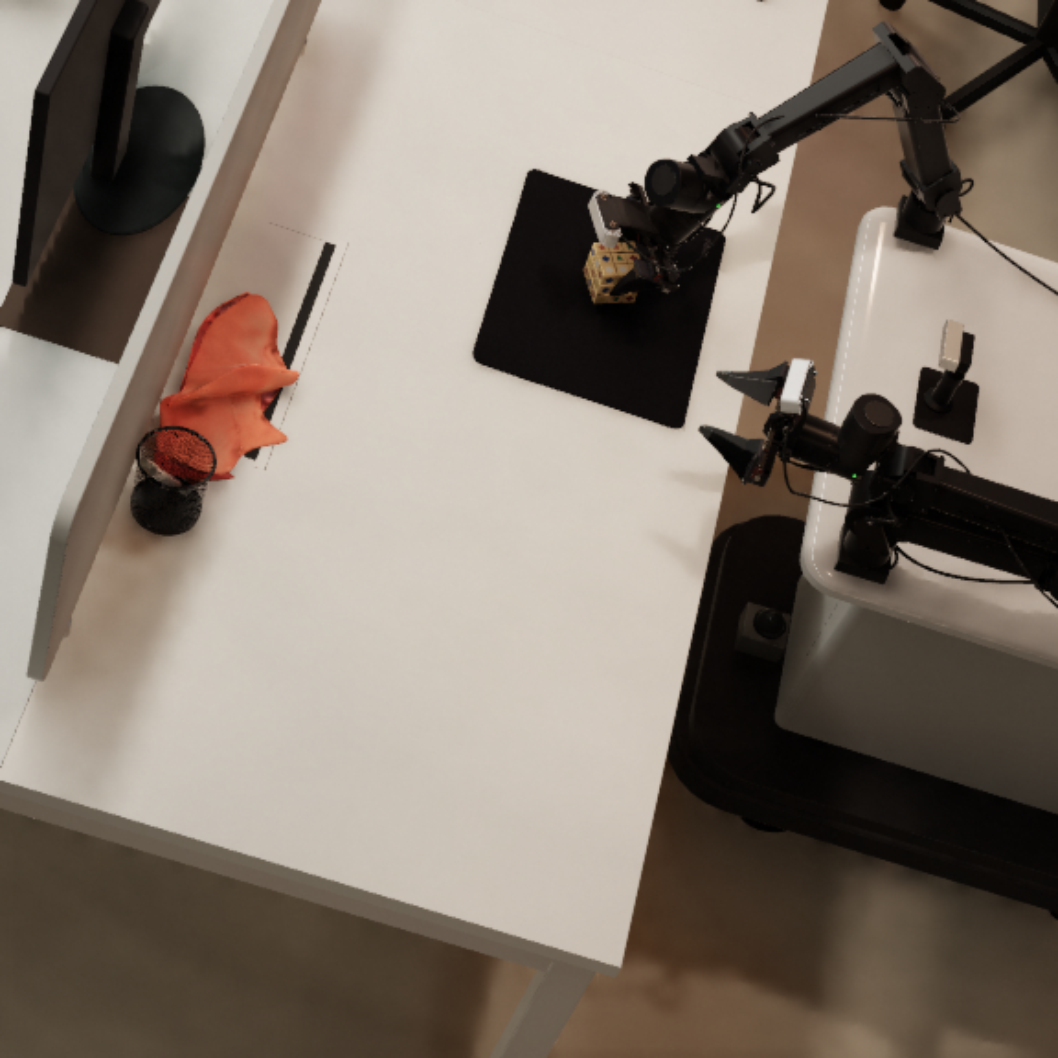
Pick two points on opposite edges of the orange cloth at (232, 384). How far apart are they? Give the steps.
Real span ≈ 17.3 cm
Edges: (193, 342), (286, 442)
Apparent span = √((286 − 193)² + (442 − 342)²) = 137 px
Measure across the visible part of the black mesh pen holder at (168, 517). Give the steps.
Real span ≈ 8.2 cm
Edges: (135, 477), (205, 485)
Apparent span = √((205 − 135)² + (485 − 477)²) = 70 px
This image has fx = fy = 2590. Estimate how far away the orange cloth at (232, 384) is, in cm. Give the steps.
Depth = focal length × real span / apparent span = 2590 × 17.3 / 137 = 327.1 cm
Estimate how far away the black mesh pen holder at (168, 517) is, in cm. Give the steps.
Depth = focal length × real span / apparent span = 2590 × 8.2 / 70 = 303.4 cm
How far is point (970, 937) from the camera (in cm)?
389.6
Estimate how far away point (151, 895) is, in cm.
354.5
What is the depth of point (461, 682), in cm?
299.0
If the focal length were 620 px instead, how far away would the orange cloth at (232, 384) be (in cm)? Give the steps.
Depth = focal length × real span / apparent span = 620 × 17.3 / 137 = 78.3 cm
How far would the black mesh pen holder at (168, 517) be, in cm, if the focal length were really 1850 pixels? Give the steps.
Depth = focal length × real span / apparent span = 1850 × 8.2 / 70 = 216.7 cm
